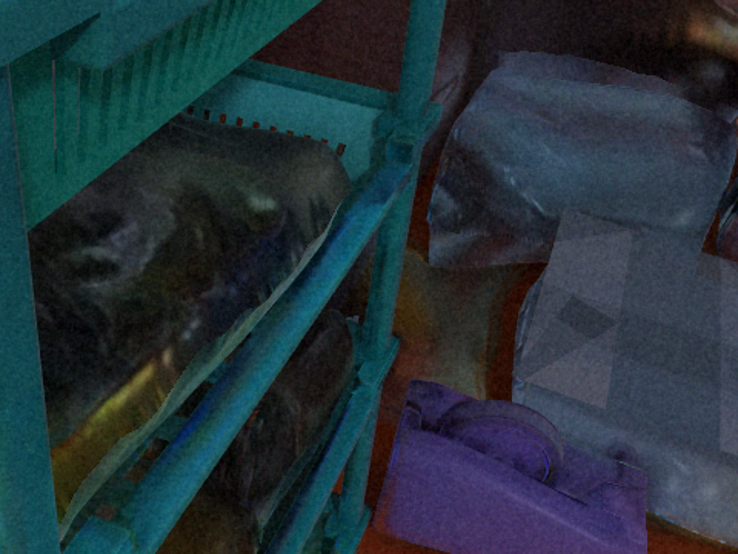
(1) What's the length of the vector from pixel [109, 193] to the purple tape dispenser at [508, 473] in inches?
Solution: Taking depth into account, pixel [109, 193] and the purple tape dispenser at [508, 473] are 15.9 inches apart.
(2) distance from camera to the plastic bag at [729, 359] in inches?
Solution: Relative to the camera, the plastic bag at [729, 359] sits at a depth of 30.8 inches.
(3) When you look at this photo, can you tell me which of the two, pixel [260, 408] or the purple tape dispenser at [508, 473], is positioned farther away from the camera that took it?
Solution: Depth comparison of pixel [260, 408] and the purple tape dispenser at [508, 473]: the farther is the purple tape dispenser at [508, 473].
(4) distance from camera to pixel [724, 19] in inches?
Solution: Along the camera's viewing axis, pixel [724, 19] is 41.5 inches out.
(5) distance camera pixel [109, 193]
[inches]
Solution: The depth of pixel [109, 193] is 13.2 inches.
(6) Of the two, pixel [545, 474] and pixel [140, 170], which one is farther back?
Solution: Of pixel [545, 474] and pixel [140, 170], the camera is farther from pixel [545, 474].
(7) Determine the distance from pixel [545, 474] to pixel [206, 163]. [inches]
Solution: The vector from pixel [545, 474] to pixel [206, 163] has a length of 15.8 inches.
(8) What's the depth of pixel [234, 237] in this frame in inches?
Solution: Along the camera's viewing axis, pixel [234, 237] is 13.4 inches out.
